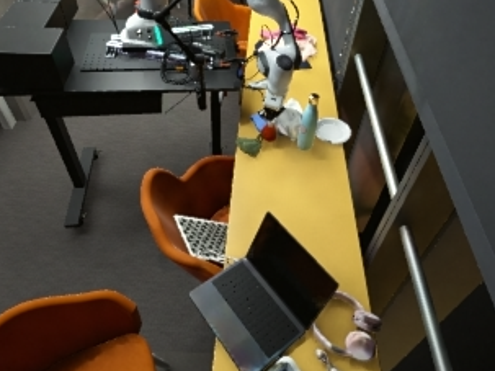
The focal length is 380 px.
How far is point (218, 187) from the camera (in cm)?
171.6
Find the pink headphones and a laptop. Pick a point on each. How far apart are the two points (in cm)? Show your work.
Pink headphones: at (363, 340), depth ~ 103.7 cm
Laptop: at (240, 299), depth ~ 113.2 cm
Gap in the image plane ~ 35.2 cm
Depth gap = 113.2 - 103.7 = 9.5 cm
Straight-line distance = sqrt(gap in the image plane**2 + depth gap**2) = sqrt(35.2**2 + 9.5**2) = 36.5 cm
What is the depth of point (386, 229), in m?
1.220
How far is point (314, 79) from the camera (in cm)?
200.1
